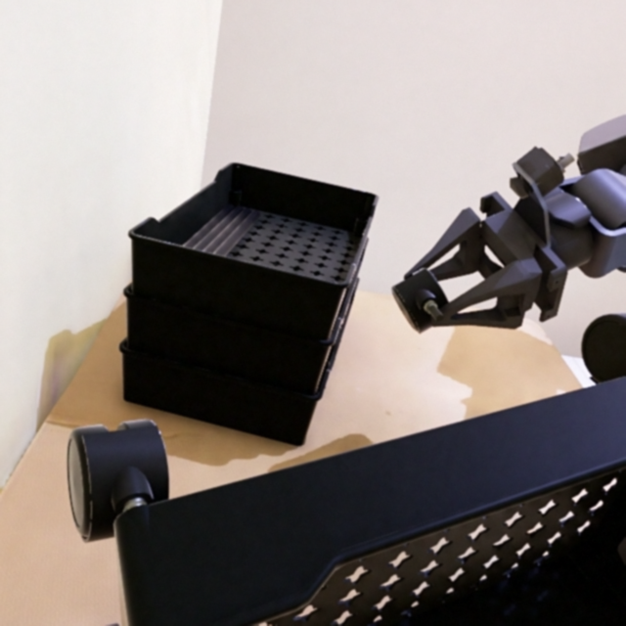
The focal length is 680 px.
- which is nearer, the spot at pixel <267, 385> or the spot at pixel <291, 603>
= spot at pixel <291, 603>
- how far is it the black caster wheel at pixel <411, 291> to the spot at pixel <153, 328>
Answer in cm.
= 23.2
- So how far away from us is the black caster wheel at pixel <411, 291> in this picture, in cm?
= 53.6
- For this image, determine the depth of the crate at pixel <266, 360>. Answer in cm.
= 59.9
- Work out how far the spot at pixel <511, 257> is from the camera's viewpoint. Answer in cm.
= 53.5
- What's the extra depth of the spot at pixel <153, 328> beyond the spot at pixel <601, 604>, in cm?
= 16.0
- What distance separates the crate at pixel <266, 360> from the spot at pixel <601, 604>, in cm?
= 31.4
